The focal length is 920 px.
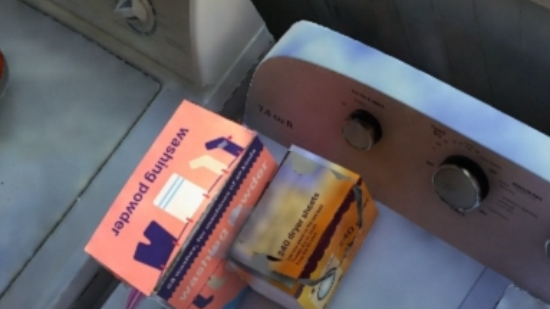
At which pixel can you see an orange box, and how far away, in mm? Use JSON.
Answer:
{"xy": [135, 249], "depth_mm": 1084}

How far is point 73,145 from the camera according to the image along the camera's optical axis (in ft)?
4.733

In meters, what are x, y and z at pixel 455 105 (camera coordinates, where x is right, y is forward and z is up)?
(0.219, 1.104, 0.059)

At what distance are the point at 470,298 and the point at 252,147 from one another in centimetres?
34.4

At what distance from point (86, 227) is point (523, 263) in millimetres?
641

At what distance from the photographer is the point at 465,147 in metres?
1.091

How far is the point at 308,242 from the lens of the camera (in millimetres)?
1123

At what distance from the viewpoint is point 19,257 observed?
1391 mm

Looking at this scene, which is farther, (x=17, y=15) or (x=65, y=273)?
(x=17, y=15)

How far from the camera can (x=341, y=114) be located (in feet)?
3.985

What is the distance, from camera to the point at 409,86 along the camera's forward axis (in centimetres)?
113.2

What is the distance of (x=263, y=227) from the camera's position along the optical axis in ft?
3.782

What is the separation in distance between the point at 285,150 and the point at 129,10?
1.006 ft

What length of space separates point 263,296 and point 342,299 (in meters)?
0.111

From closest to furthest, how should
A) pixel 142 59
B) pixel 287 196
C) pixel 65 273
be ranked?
pixel 287 196
pixel 65 273
pixel 142 59

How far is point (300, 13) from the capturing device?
6.096ft

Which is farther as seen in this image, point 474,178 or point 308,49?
point 308,49

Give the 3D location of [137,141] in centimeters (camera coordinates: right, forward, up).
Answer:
(-21.0, 141.7, 2.0)
